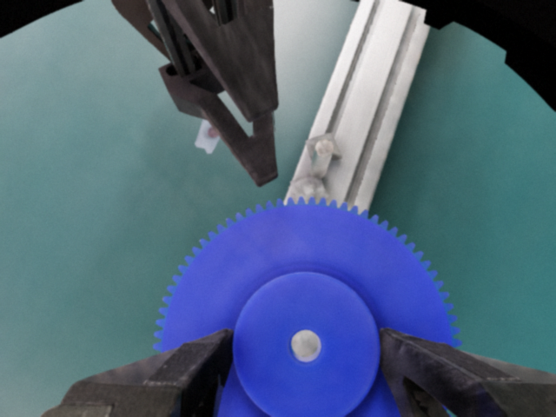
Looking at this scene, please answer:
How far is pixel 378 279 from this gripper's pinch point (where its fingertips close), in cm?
3.8

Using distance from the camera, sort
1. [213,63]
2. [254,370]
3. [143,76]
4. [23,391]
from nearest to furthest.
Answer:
[213,63] → [254,370] → [23,391] → [143,76]

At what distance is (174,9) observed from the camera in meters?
0.143

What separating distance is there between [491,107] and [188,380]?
352 millimetres

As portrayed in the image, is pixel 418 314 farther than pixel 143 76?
No

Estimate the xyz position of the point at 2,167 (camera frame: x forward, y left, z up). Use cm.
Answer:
(35.6, 22.7, 3.4)

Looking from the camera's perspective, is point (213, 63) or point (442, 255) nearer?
point (213, 63)

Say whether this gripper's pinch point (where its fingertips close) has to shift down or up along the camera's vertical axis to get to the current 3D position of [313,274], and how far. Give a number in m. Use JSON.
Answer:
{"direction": "up", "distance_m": 0.024}

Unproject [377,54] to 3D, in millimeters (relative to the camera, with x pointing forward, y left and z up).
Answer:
(340, -78, 121)

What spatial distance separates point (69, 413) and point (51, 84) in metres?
0.357

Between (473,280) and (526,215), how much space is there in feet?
0.226

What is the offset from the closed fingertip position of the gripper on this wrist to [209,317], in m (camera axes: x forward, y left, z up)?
(0.008, 0.038, 0.006)

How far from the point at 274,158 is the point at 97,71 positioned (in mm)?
235

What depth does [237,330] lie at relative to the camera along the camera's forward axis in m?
0.165

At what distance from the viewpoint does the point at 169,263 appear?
1.105 ft

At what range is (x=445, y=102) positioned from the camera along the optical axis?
36.3 cm

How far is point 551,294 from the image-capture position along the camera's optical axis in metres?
0.327

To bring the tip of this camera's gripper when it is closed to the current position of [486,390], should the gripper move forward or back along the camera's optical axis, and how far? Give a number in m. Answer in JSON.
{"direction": "back", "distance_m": 0.079}

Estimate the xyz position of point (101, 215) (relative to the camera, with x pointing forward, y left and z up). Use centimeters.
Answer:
(34.6, 14.2, -0.5)

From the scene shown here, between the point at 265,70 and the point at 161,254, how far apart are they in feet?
0.752

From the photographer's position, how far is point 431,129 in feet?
1.175

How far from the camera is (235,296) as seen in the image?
178mm

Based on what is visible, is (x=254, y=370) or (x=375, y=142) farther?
(x=375, y=142)

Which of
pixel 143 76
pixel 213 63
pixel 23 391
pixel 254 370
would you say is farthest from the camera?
pixel 143 76

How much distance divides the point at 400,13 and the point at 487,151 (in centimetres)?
13.2

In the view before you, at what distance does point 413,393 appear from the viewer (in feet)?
0.455

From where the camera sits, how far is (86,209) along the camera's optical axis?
1.140ft
